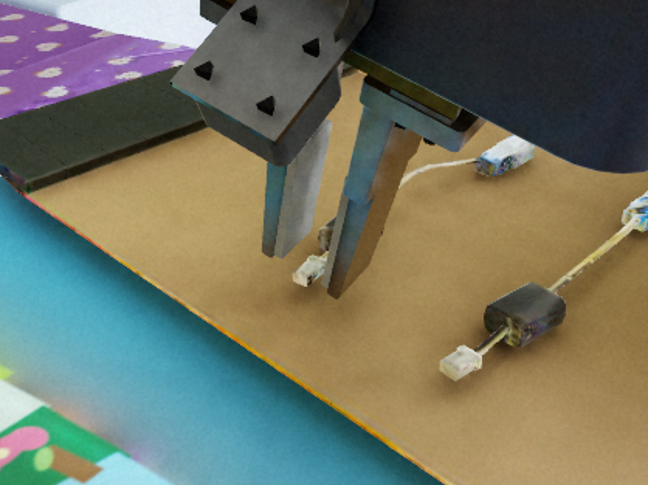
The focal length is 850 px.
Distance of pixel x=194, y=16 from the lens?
~81.8 inches
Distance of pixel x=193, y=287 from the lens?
~11.4 inches
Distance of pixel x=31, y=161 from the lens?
~14.3 inches
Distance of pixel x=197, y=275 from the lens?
~11.6 inches
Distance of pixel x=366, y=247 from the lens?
~10.2 inches
